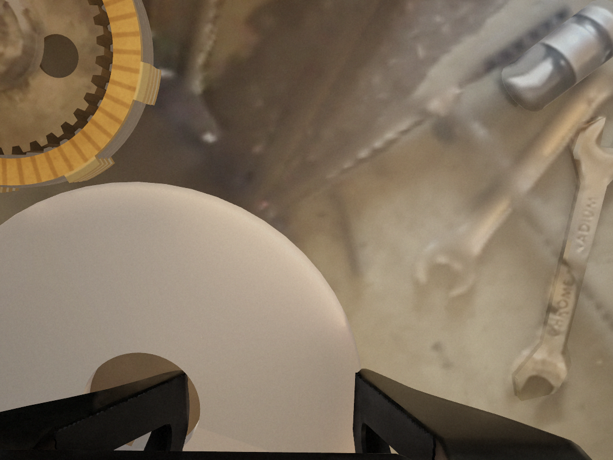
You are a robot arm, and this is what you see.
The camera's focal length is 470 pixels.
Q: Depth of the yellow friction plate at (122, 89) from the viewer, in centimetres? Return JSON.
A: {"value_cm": 19.2}
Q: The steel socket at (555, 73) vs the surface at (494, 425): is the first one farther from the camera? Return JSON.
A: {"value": true}
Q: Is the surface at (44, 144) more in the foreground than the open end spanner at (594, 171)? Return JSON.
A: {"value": true}
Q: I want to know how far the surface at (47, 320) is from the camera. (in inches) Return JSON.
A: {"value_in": 4.8}
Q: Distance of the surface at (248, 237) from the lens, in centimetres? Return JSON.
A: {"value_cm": 11.9}
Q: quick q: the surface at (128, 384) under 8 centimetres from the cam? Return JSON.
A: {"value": false}
